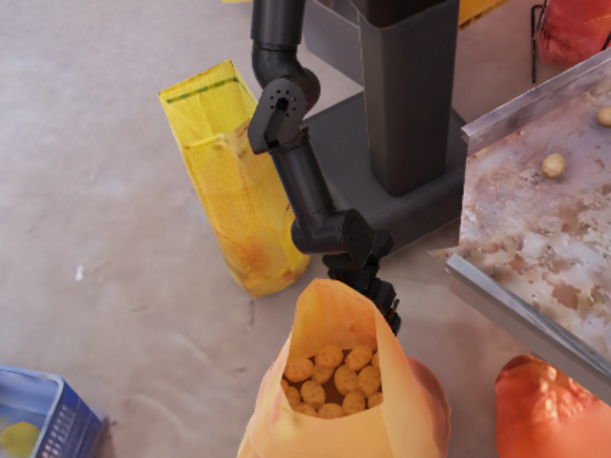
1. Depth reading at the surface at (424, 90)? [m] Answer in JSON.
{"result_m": 1.46}
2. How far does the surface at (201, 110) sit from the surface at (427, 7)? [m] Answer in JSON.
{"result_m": 0.58}
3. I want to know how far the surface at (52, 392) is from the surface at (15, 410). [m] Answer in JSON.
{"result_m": 0.27}
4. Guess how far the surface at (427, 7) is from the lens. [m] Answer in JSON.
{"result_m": 1.27}
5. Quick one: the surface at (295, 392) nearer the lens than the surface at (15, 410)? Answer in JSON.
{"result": true}
